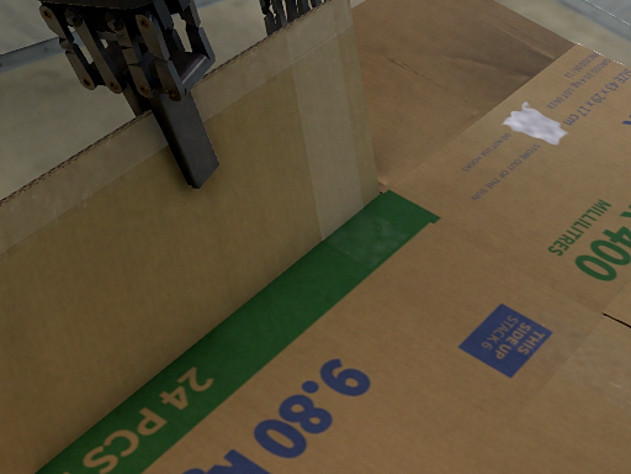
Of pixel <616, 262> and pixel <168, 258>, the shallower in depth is pixel <168, 258>.
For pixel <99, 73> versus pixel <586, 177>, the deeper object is pixel <586, 177>.
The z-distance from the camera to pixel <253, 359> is 0.808 meters.
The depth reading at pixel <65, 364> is 0.732 meters.
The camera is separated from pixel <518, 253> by 0.912 meters.
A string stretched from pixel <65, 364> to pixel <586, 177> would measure 0.418 meters.
